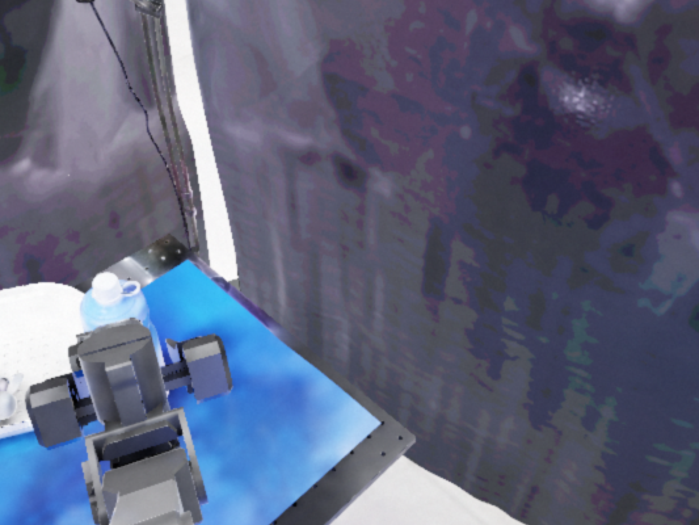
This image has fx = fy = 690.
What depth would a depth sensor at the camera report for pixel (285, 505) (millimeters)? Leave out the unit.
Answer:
747
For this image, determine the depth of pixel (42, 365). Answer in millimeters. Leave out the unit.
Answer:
863
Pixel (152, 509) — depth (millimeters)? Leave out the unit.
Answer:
373
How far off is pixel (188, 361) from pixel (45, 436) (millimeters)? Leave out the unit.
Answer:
144
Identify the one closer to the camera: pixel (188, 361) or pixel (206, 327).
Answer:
pixel (188, 361)
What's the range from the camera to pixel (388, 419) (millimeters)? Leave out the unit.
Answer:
832
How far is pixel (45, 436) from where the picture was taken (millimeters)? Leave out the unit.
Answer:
625
